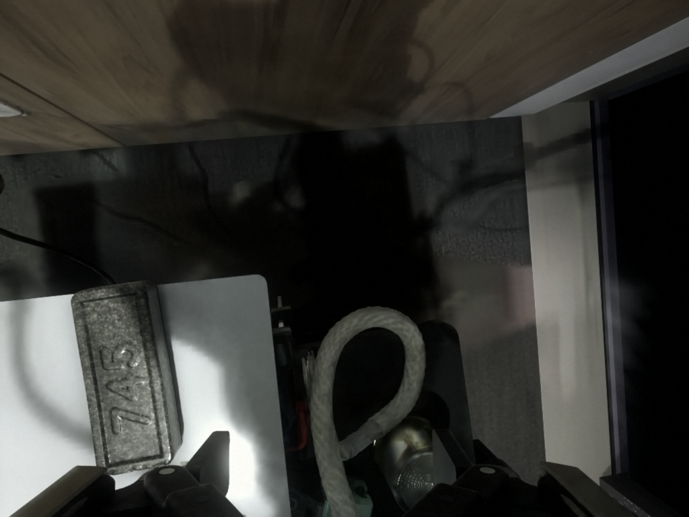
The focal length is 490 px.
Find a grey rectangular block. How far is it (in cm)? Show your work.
Position in the image: (124, 430)
Opposite edges: (113, 284), (142, 469)
Span in the image = √((142 − 113)² + (469 − 284)²) = 187 px
Physical span ≈ 12.6 cm
Distance = focal length × physical span ÷ span in the image = 490 × 12.6 ÷ 187 = 33.0 cm
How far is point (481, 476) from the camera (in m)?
0.13
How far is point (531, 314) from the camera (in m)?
1.38
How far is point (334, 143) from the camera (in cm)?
126.1
